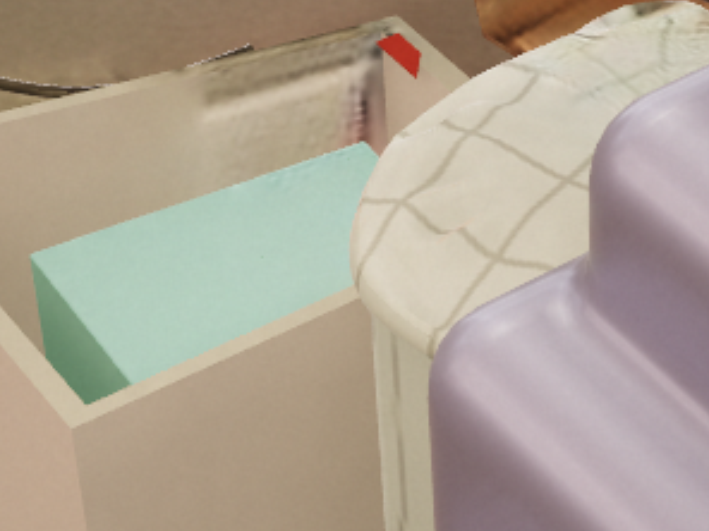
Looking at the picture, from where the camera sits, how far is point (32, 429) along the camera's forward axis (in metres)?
1.619

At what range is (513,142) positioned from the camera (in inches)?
56.93

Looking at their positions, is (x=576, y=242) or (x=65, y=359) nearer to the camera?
(x=576, y=242)

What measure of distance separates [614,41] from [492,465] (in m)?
0.521

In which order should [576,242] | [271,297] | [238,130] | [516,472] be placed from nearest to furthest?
[516,472] → [576,242] → [271,297] → [238,130]

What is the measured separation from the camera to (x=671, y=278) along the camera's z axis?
965 mm

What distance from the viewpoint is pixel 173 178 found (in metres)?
1.802

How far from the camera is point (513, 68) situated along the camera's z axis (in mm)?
1495

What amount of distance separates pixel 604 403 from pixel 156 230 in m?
0.748

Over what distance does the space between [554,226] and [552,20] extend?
0.243 metres

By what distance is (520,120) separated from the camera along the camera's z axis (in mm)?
1457

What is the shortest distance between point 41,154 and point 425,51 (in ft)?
0.709

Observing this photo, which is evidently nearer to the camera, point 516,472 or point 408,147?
point 516,472

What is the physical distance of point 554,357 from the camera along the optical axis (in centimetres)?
100.6

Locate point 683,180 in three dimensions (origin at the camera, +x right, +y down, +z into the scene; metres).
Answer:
(0.098, -0.025, 0.959)

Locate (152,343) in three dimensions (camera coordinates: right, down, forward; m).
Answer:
(-0.103, 0.040, 1.647)

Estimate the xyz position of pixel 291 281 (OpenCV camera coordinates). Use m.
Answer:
(-0.033, 0.008, 1.677)

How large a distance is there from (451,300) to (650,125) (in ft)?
1.388

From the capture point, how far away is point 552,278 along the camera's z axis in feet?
3.401

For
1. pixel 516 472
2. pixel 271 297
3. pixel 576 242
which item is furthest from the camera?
pixel 271 297

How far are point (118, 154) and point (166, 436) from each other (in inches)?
9.19

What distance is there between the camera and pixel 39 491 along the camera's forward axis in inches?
65.09
